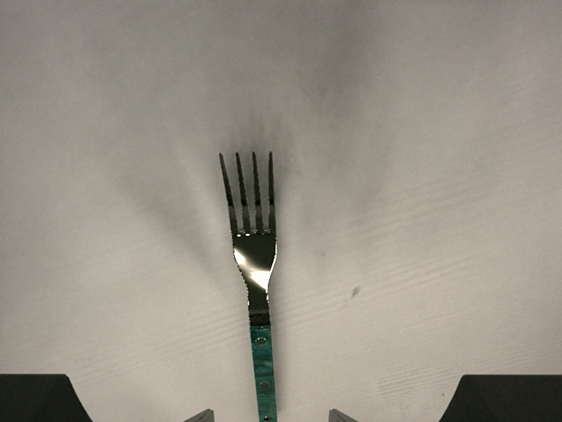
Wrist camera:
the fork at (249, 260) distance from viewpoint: 180 millimeters
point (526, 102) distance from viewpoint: 147 millimeters
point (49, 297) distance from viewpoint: 195 millimeters
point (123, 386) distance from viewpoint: 243 millimeters
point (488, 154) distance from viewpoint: 160 millimeters
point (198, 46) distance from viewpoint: 130 millimeters
